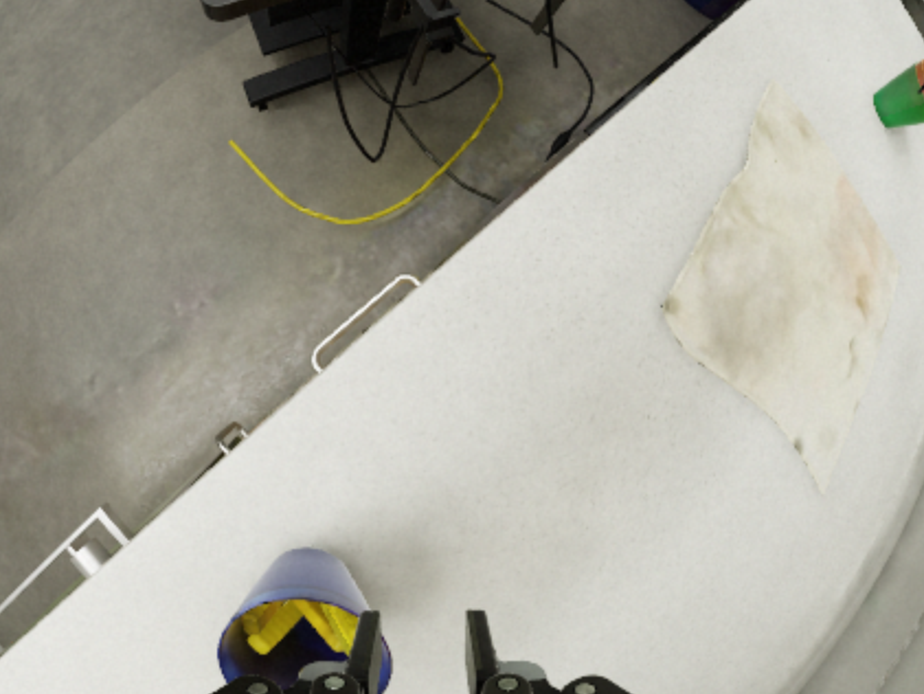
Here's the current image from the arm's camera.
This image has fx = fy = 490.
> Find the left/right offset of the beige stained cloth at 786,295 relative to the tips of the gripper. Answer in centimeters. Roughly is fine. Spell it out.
right thirty centimetres
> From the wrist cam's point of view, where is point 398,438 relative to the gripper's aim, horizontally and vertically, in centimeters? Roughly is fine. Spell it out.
left one centimetre and up four centimetres
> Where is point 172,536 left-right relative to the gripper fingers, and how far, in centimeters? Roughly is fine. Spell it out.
left fifteen centimetres
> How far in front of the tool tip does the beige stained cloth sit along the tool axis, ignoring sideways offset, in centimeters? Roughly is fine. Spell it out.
nineteen centimetres
